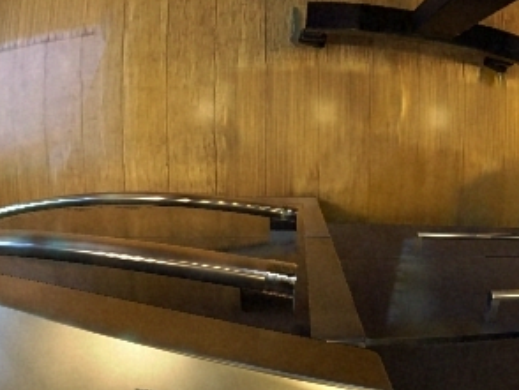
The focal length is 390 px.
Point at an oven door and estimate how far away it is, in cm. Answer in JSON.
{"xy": [276, 212], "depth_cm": 58.3}
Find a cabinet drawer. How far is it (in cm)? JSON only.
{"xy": [355, 235], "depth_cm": 82.7}
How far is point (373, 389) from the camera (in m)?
0.16
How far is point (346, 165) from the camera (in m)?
1.02
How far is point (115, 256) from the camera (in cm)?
27.8
